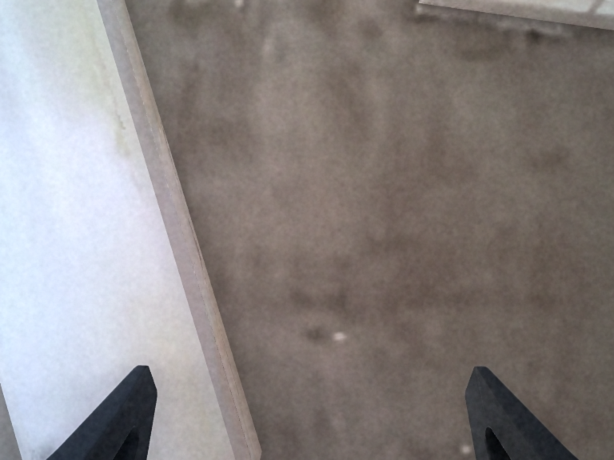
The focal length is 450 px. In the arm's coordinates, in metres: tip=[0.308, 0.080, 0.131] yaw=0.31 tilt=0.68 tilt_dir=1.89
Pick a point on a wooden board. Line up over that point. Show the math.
Wooden board: pixel (237, 390)
Spot straight below the gripper: (310, 324)
Error right in the picture ≈ -0.033 m
Error up in the picture ≈ -0.027 m
Picture right, in the arm's axes = (cos(yaw), sin(yaw)) = (cos(0.31), sin(0.31)) = (0.952, 0.305)
Picture up, in the arm's axes = (-sin(yaw), cos(yaw)) = (-0.305, 0.952)
Move = error right × picture right + error up × picture up = -0.033 × (0.952, 0.305) + (-0.027) × (-0.305, 0.952) = (-0.023, -0.036) m
Target = tip + move = (0.308, 0.080) + (-0.023, -0.036) = (0.285, 0.044) m
Length of the move = √((-0.023)² + (-0.036)²) = 0.043 m
Lined up to begin with (within 0.02 m)? 0.043 ≥ 0.02, so no
